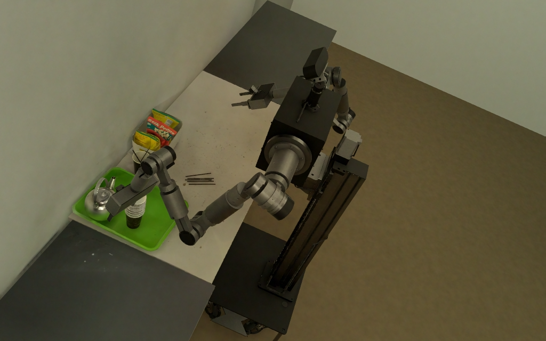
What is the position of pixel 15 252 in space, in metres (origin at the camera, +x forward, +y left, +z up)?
(1.370, 0.831, -0.266)

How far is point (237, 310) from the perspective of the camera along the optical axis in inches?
78.28

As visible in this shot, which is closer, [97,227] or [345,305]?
[97,227]

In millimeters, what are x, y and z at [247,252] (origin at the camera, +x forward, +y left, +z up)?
(2219, 135, -428)

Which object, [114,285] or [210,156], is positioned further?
[210,156]

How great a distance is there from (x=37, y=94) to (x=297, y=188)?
2.156m

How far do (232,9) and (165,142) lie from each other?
106.5 centimetres

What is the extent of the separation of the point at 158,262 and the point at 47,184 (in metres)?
0.481

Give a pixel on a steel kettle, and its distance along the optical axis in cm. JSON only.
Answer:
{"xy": [97, 212], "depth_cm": 158.6}

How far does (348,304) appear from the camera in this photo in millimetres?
2572

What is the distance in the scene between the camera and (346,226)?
9.804 feet

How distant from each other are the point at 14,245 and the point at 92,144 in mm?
426

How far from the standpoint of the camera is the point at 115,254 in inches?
61.80

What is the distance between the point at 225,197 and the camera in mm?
1249

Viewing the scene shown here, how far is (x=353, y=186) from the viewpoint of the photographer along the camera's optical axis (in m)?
1.564

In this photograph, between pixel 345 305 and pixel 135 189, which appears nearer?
pixel 135 189

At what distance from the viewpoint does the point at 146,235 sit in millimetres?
1654

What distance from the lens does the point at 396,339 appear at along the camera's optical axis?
2506 millimetres
